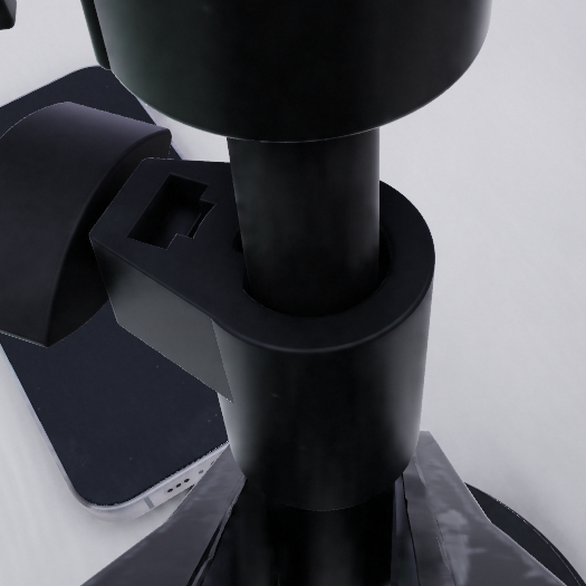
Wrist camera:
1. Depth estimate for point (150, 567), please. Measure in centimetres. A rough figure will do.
10
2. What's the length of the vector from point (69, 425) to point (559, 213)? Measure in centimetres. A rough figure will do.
15
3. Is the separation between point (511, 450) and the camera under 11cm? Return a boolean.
False
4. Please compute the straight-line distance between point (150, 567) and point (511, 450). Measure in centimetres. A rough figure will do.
17
